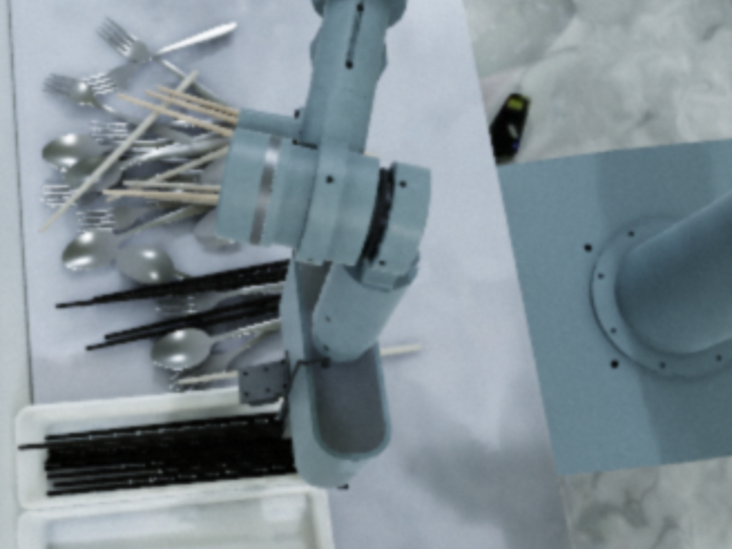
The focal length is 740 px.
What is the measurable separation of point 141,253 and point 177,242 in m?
0.04

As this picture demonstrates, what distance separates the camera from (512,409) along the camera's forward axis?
74.2cm

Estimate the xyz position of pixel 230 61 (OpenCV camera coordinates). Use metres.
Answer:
(-0.148, -0.228, 0.810)

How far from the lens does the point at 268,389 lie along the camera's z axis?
1.691 ft

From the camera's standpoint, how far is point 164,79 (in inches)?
31.24

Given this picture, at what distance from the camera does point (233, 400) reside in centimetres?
68.0

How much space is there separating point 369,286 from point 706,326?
843mm

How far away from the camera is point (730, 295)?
1.00 m

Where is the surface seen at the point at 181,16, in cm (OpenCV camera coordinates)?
(-20.4, -28.0, 81.8)

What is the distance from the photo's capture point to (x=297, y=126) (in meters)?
0.35

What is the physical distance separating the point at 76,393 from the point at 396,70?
18.79 inches

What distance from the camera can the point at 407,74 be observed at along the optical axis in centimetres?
83.4

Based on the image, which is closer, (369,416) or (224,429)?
(369,416)

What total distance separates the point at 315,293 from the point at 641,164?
96.3cm

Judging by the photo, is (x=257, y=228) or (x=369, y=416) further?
(x=369, y=416)

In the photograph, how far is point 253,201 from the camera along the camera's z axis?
32.4cm

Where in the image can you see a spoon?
[92, 255]
